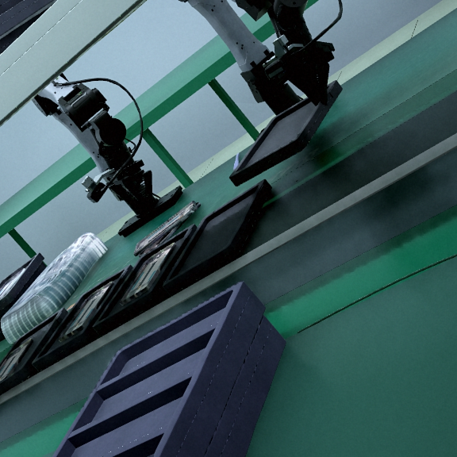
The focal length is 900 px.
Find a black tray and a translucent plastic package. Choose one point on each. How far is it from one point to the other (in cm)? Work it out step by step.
Black tray: pixel (272, 142), depth ≈ 167.0 cm
Translucent plastic package: pixel (22, 312), depth ≈ 212.1 cm
Difference across the image ≈ 62.4 cm
Depth difference = 212.1 − 167.0 = 45.1 cm
Distance = √(difference across the image² + depth difference²) = √(62.4² + 45.1²) = 77.0 cm
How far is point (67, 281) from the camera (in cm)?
216.8
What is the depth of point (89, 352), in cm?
162.4
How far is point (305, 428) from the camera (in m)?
0.864
